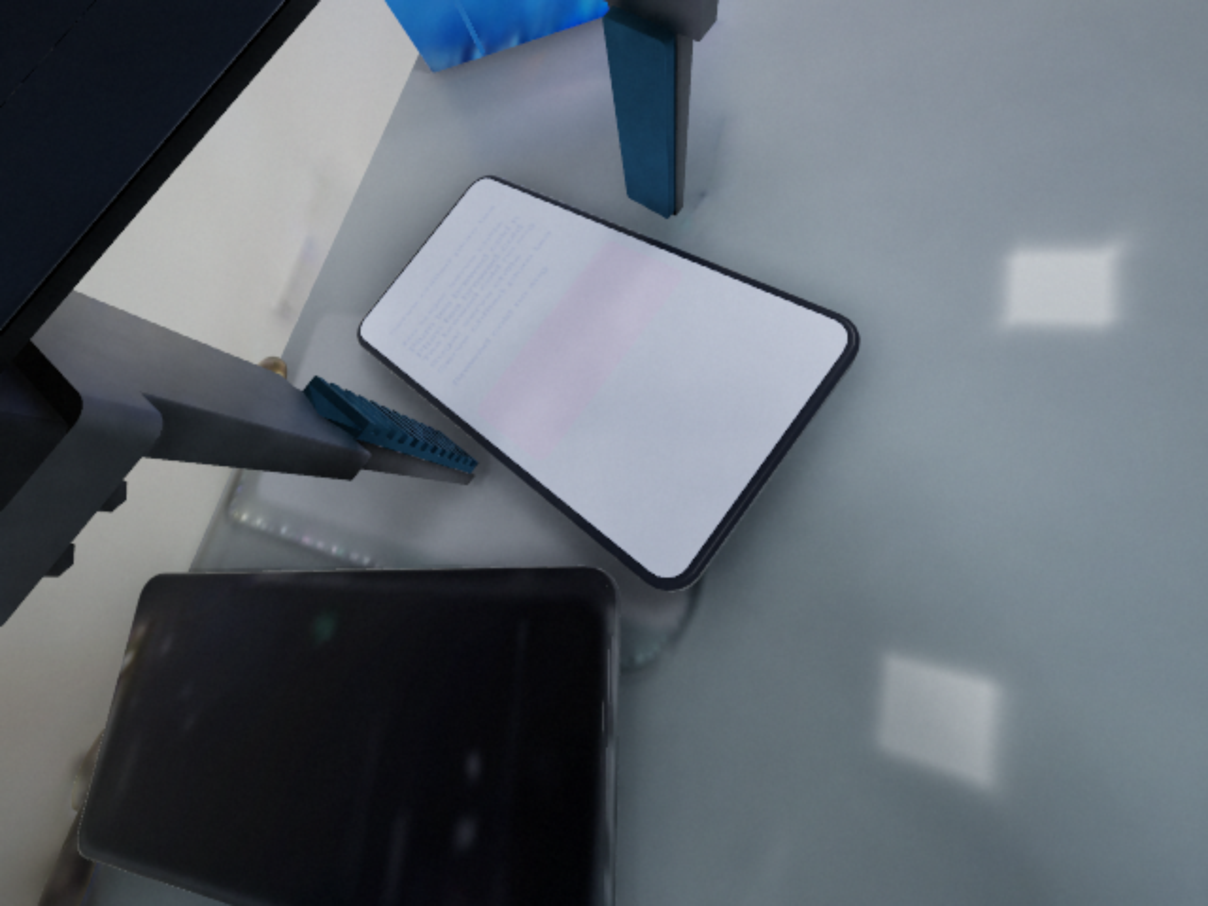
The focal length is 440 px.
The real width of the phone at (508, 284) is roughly 8.1 centimeters.
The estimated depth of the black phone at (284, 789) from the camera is 11.5 centimeters.
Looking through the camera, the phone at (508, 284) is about 14.6 centimeters away.
